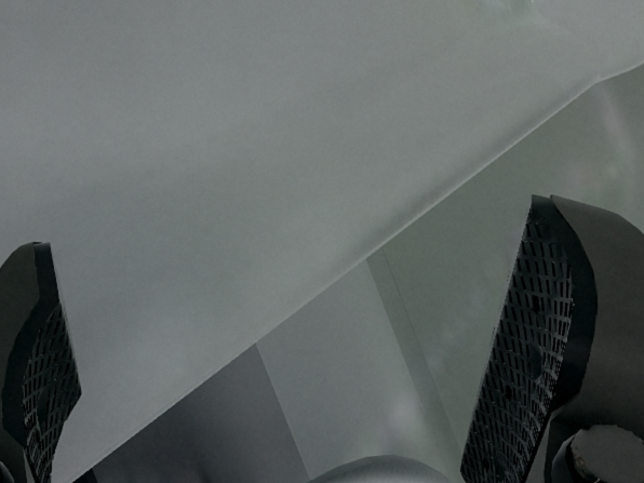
The distance from the camera to the point at column 598, row 333 is 8.7 cm.
The straight-line distance between the point at column 599, row 385 and the point at column 188, row 278 is 15.8 cm.
Out of the point at column 188, row 278 and the point at column 599, row 385, closest to the camera is the point at column 599, row 385.
